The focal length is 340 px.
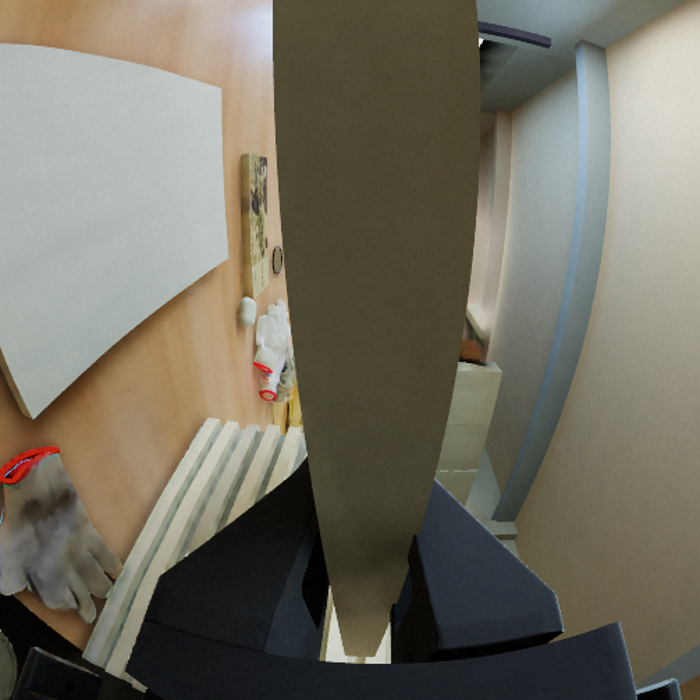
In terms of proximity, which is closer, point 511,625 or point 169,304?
point 511,625

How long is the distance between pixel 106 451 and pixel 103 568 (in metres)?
0.120

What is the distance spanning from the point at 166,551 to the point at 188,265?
1.086 ft

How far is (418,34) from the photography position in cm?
1.9

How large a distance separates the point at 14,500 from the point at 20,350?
107 mm

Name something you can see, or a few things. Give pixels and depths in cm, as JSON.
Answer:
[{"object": "dirty grey glove", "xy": [60, 530], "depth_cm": 17.9}, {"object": "white glove", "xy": [266, 393], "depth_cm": 72.7}]

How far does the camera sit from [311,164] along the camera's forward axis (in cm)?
2.5

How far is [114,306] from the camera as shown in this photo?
0.258 m

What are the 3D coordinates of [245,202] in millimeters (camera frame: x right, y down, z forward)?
(-180, -254, 536)

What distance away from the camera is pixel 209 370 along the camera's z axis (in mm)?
495

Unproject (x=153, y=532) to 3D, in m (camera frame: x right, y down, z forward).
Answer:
(-0.219, 0.203, 0.302)

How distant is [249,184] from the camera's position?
20.57 inches

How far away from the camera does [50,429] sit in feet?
0.651

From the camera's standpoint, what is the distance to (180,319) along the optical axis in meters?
0.403

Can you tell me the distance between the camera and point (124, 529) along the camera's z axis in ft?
0.923

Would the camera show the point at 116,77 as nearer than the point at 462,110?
No

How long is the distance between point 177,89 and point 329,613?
0.565 metres
